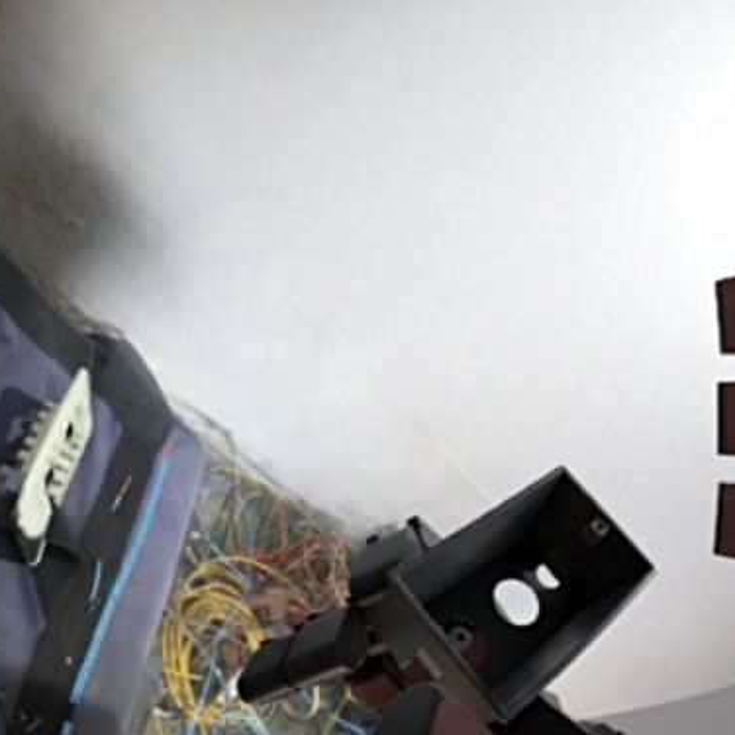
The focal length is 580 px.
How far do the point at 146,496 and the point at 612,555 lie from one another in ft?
1.118

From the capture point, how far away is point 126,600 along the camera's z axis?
36.7cm

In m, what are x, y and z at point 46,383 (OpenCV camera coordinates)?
(-0.238, 0.009, 0.386)

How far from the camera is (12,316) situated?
38.0cm

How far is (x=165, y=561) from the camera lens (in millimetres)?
417

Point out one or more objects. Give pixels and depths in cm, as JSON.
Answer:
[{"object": "cream switch plate", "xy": [46, 455], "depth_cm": 30.4}, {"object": "black outlet box", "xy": [506, 671], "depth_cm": 20.8}]

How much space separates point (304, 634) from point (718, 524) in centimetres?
17.1

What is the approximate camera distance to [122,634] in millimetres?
353

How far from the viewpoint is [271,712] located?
2.635 ft

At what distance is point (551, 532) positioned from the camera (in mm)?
244

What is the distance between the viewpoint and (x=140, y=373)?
1.471 feet

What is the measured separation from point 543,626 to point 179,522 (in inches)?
12.57

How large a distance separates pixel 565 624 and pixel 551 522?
0.047 meters

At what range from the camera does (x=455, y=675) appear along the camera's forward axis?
0.168 meters

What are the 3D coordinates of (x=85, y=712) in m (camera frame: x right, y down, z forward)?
(-0.186, 0.220, 0.299)
